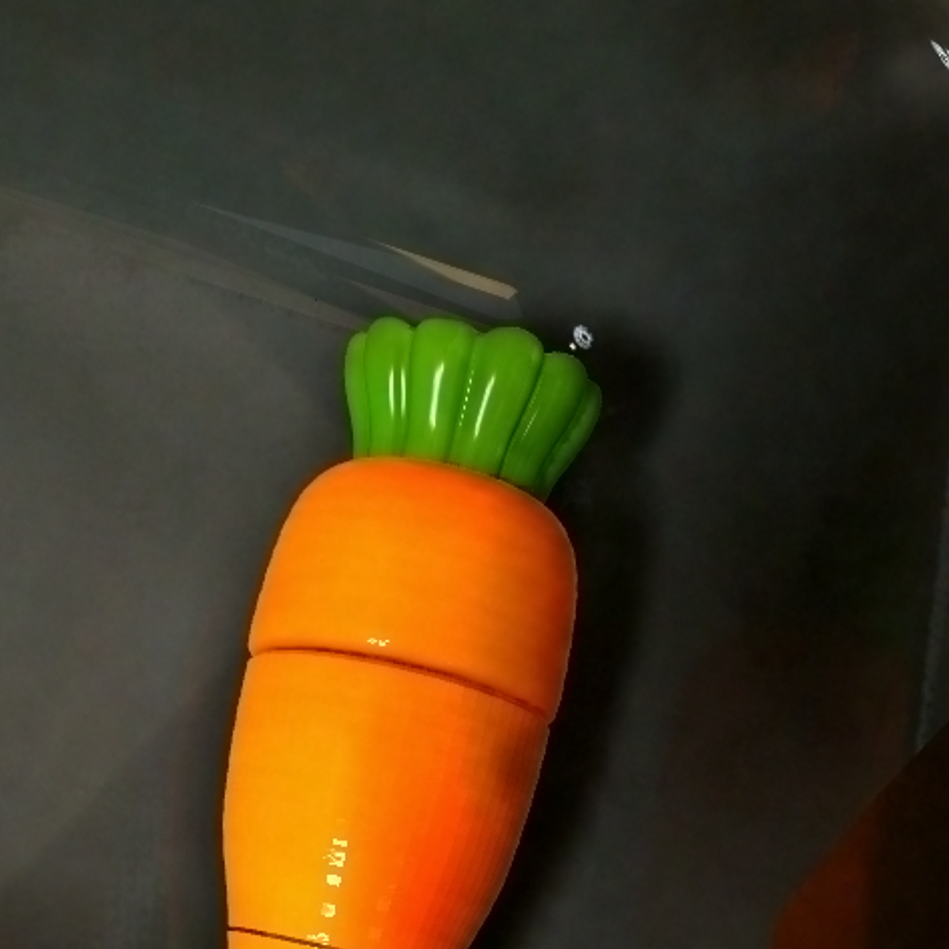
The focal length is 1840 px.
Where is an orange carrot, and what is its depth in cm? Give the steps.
Location: (394, 765)
Edges: (259, 600), (565, 674)
Apparent size = √((565 − 259)² + (674 − 600)²) = 315 px
Actual size ≈ 3.6 cm
Depth = focal length × actual size / apparent size = 1840 × 3.6 / 315 = 21.0 cm
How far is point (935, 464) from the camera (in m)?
0.194
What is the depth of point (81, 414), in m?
0.231
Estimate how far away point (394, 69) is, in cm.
22.5
